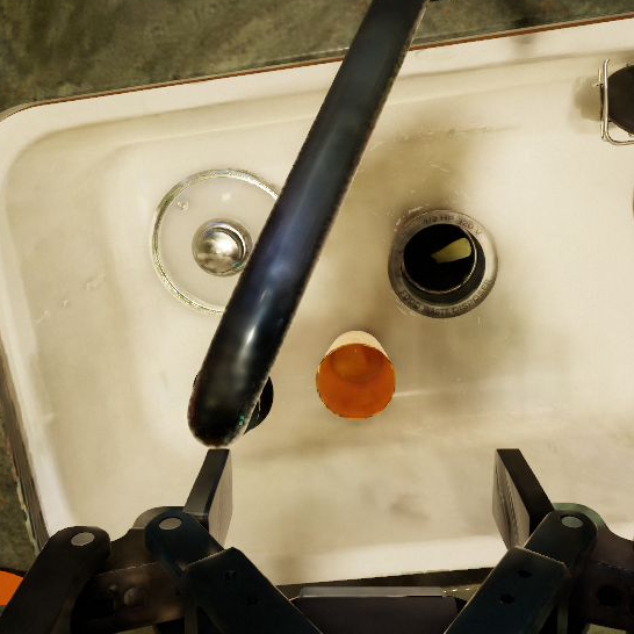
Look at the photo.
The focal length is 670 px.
hand lateral shift for the faucet spout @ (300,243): 0.020 meters left
distance, fingertips to the wire sponge caddy: 0.401 meters
point (189,115) relative offset (hand frame): 0.121 meters left, 0.115 meters up, 0.329 meters forward
sideways move to point (599,33): 0.171 meters right
camera depth of the faucet spout: 0.218 meters
the faucet spout vert. offset from the gripper axis, wrist cam: 0.067 meters up
sideways move to point (280,208): 0.027 meters left
